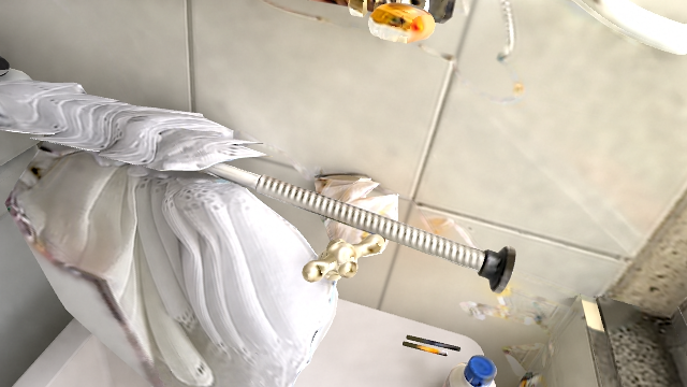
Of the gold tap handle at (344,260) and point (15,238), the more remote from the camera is point (15,238).
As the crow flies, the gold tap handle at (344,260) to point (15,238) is 0.465 meters.
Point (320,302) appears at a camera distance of 0.424 meters.
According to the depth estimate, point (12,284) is 0.606 meters from the camera.
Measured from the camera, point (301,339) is 0.414 meters away.
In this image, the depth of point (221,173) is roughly 0.446 meters.
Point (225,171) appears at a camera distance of 0.445 meters.
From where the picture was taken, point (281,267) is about 0.426 meters away.
